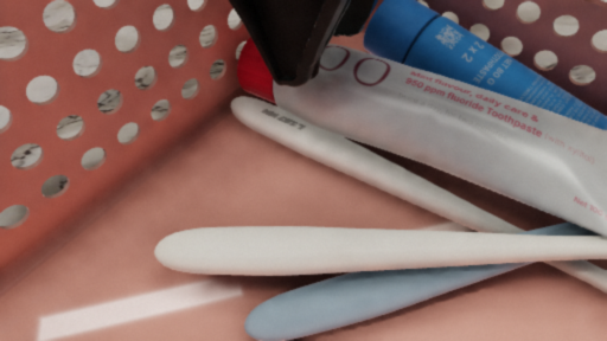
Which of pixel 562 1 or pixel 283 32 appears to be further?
pixel 562 1

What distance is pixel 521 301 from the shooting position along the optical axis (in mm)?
132

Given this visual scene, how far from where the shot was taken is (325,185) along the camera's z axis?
0.160m

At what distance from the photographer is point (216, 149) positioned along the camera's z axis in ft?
0.564

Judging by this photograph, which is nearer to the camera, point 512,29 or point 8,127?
point 8,127

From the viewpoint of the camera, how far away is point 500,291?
13.4cm

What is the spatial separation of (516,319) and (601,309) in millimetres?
28

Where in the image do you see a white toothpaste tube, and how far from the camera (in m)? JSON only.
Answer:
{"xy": [511, 137], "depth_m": 0.128}

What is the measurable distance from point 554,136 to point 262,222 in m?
0.102

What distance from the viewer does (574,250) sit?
0.380 ft

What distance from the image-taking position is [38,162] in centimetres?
12.8

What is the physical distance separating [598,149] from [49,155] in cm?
17.5

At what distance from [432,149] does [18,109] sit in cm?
12.7

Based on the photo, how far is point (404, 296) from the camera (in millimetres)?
121

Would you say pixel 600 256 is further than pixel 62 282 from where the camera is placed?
No

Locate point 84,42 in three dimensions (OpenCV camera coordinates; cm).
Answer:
(-6.5, -3.8, 12.0)

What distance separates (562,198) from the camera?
0.397ft

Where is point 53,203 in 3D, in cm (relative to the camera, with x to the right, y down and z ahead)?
(-8.5, 1.1, 13.9)

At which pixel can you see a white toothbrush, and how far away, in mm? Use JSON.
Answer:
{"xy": [396, 250], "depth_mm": 116}
